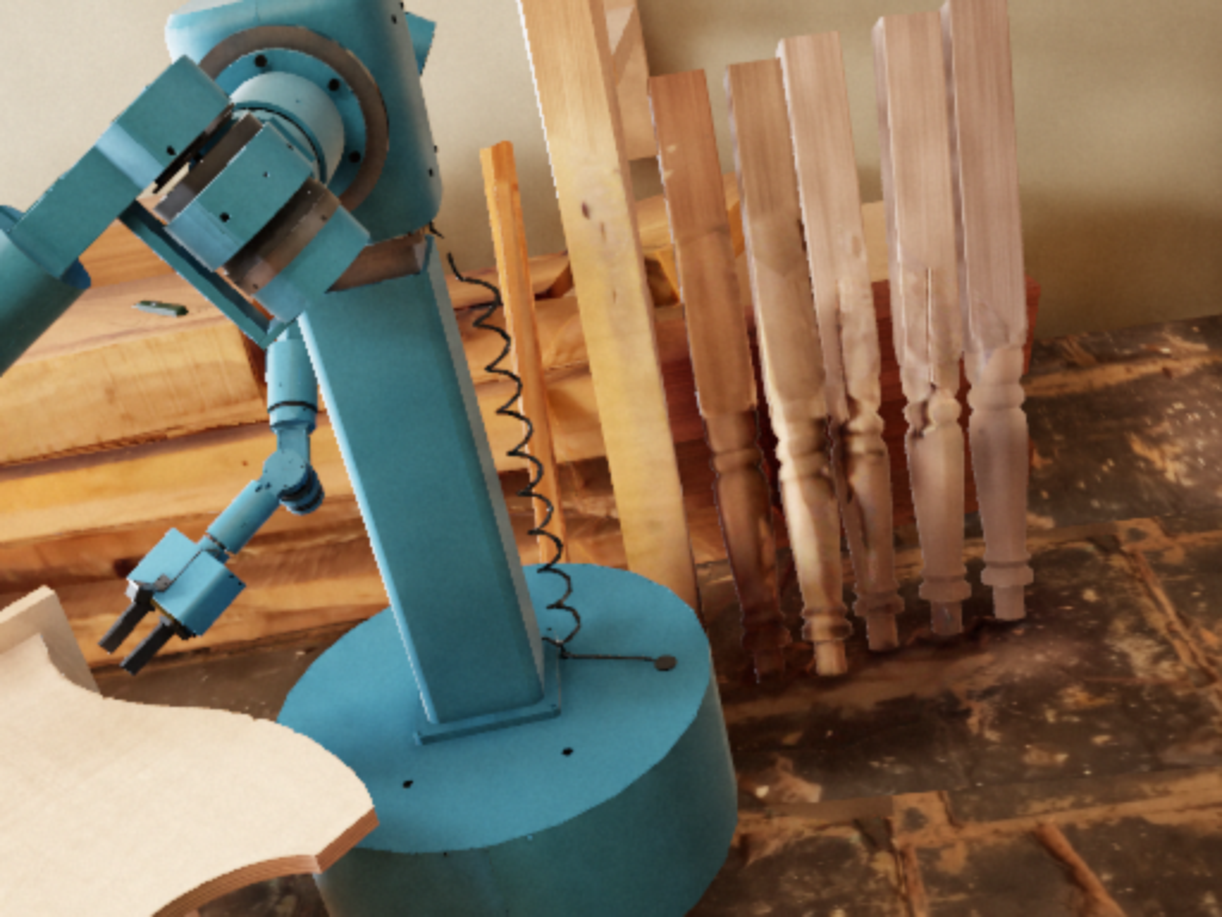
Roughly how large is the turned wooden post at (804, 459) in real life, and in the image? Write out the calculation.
Real size ≈ 92.0 cm
Edges: (752, 62), (833, 675)
Size in pixels = √((833 - 752)² + (675 - 62)²) = 618 px
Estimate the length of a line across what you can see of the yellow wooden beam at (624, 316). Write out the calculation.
Real size ≈ 10.3 cm
Edges: (582, 323), (651, 312)
Size in pixels = √((651 - 582)² + (323 - 312)²) = 70 px
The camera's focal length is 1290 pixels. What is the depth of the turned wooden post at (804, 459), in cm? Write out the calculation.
Depth = focal length × real size / size in pixels = 1290 × 92.0 / 618 = 192.0 cm
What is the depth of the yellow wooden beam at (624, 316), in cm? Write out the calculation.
Depth = focal length × real size / size in pixels = 1290 × 10.3 / 70 = 189.8 cm
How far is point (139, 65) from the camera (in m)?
2.733
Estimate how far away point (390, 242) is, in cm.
127.2
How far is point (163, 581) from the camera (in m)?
1.598
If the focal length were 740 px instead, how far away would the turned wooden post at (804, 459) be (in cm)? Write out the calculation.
Depth = focal length × real size / size in pixels = 740 × 92.0 / 618 = 110.2 cm
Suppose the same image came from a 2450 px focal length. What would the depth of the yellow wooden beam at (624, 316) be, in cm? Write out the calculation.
Depth = focal length × real size / size in pixels = 2450 × 10.3 / 70 = 360.5 cm
